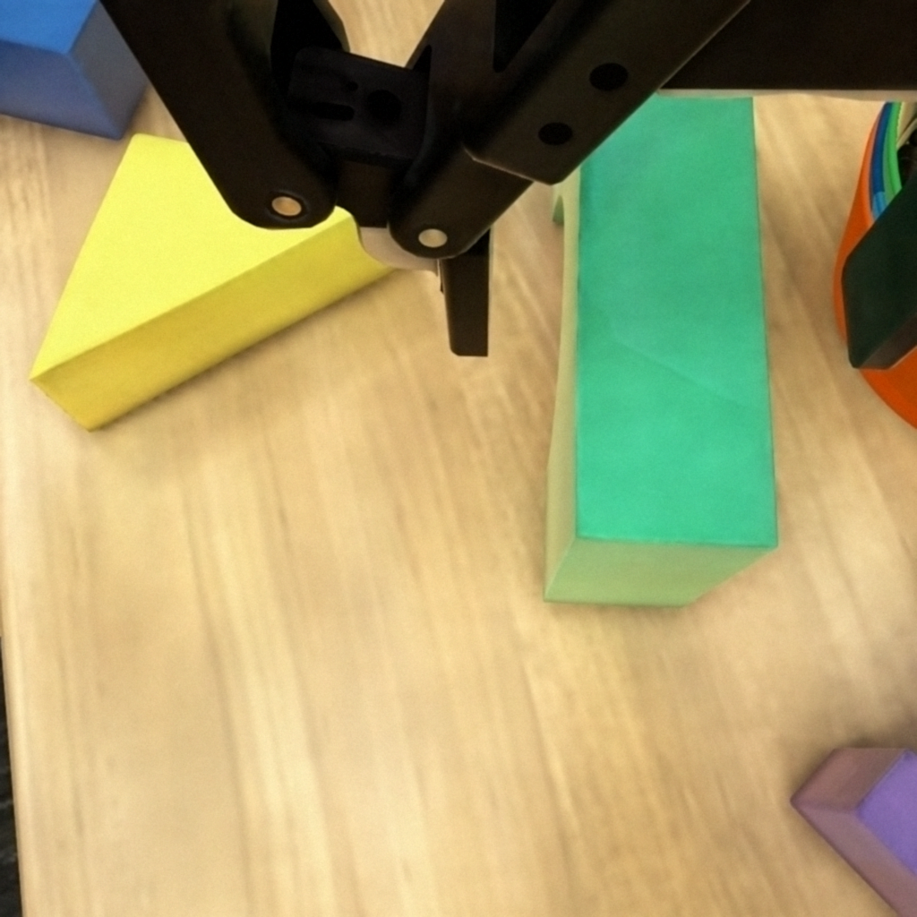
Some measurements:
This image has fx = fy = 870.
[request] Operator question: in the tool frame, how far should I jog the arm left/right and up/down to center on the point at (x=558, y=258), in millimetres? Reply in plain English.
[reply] The alignment correction needed for the point at (x=558, y=258) in the gripper's frame is 11 millimetres left and 63 millimetres up.
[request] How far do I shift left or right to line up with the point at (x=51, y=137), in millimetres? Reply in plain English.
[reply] The TCP must translate sideways to align with the point at (x=51, y=137), by 170 millimetres left.
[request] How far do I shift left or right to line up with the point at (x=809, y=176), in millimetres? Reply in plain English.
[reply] The TCP must translate sideways to align with the point at (x=809, y=176), by 67 millimetres right.
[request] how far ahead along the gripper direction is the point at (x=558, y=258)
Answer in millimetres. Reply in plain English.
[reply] The along-axis distance from the fingertips to the point at (x=558, y=258) works out to 79 millimetres.
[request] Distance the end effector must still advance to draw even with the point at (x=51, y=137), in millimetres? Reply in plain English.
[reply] The remaining forward travel before the fingers are even with the point at (x=51, y=137) is 78 millimetres.
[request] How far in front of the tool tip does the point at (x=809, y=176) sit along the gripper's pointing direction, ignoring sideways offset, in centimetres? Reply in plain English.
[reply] Looking down the gripper's axis, the fingertips are behind the point at (x=809, y=176) by 7.9 centimetres.
